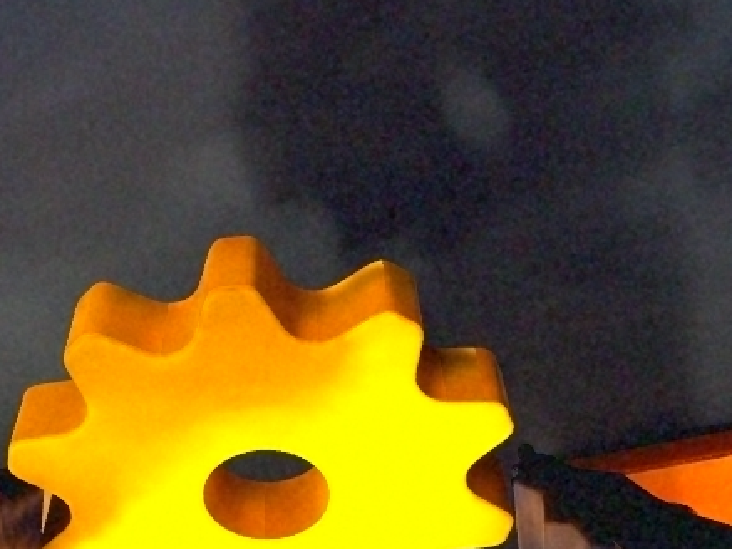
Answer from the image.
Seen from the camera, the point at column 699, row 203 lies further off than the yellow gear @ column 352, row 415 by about 5.1 cm.
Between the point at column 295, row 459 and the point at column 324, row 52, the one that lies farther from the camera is the point at column 295, row 459.
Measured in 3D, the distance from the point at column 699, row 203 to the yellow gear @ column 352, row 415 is 7.5 cm.
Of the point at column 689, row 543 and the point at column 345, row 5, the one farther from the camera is the point at column 345, row 5.
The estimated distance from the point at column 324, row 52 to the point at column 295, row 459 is 7.2 cm.
